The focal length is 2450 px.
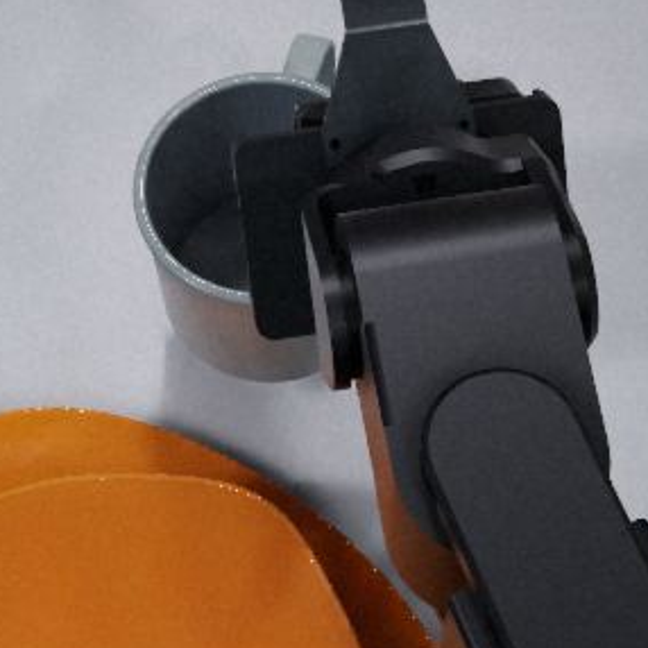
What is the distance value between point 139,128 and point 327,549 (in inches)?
7.83

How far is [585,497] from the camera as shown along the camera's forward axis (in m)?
0.619

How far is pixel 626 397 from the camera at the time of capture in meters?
0.918

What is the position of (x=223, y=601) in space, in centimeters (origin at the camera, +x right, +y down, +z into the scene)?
(-3.4, 9.5, 83.6)

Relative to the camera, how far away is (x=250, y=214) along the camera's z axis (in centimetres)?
75.1

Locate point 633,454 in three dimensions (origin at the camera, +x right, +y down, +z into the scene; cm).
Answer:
(11.5, 4.8, 90.8)

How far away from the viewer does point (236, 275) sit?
0.905 meters

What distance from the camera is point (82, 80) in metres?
0.979

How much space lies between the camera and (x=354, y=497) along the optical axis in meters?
0.900

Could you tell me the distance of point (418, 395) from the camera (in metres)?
0.641

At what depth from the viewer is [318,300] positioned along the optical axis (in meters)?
0.682

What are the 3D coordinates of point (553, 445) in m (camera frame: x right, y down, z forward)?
(0.059, 0.031, 0.624)

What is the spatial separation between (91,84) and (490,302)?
0.365 metres

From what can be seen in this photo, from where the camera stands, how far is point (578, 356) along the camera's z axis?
2.119 ft
